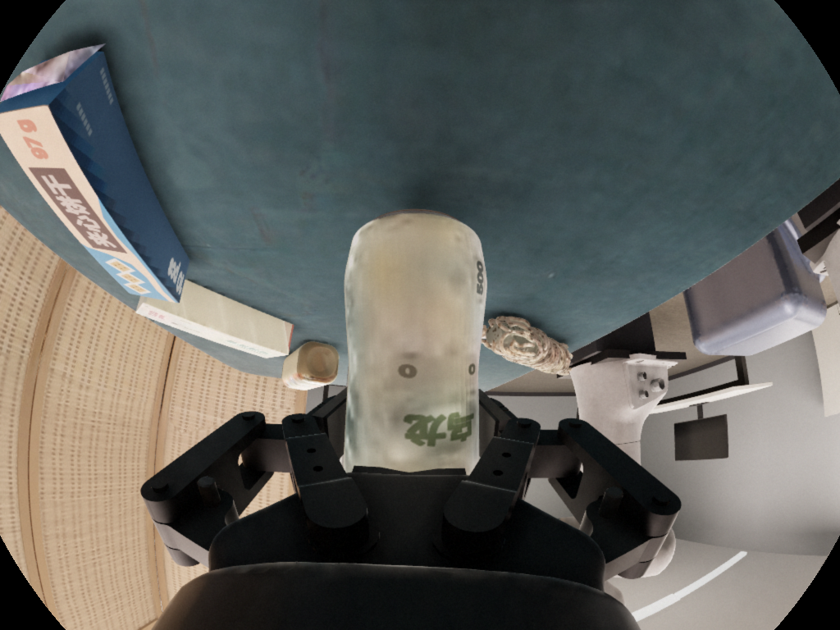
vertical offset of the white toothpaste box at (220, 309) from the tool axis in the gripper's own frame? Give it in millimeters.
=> Shift 28 millimeters up.
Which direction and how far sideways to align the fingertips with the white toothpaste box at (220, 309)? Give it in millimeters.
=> From here, 211 millimeters left.
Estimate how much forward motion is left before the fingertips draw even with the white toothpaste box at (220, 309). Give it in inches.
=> That'd be 6.4 inches.
